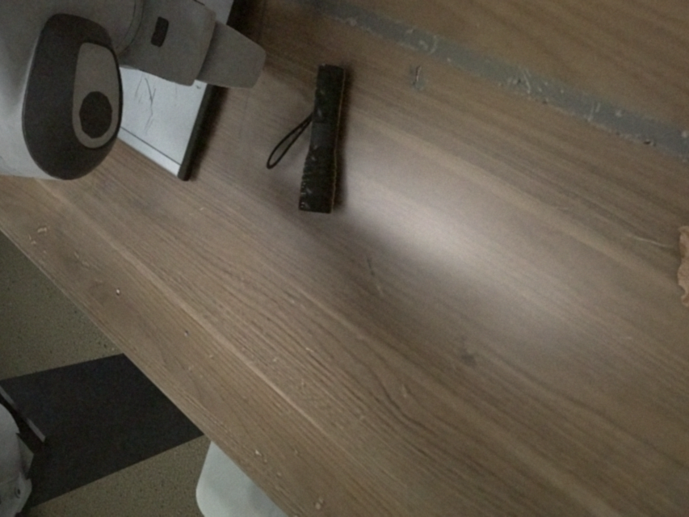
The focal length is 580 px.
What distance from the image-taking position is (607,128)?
0.43m

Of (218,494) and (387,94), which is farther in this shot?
(218,494)

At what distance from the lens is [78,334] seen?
2153 millimetres

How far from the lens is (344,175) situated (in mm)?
547

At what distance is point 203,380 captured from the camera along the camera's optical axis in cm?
65.3

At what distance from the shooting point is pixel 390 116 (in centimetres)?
52.0

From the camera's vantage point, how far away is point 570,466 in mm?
456

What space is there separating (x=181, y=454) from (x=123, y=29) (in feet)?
5.62

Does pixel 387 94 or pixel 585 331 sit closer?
pixel 585 331

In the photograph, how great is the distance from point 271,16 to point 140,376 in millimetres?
705

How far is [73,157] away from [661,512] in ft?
1.59

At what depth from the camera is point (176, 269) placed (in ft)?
2.19

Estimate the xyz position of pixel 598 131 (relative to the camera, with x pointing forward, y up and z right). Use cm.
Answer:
(43.5, 9.4, 18.7)

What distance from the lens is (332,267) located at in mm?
559

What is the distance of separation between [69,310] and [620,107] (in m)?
2.16

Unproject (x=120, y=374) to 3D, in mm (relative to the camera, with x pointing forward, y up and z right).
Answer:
(1020, -204, -393)

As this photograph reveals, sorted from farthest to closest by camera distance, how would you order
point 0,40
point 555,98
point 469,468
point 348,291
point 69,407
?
point 69,407 → point 348,291 → point 469,468 → point 555,98 → point 0,40
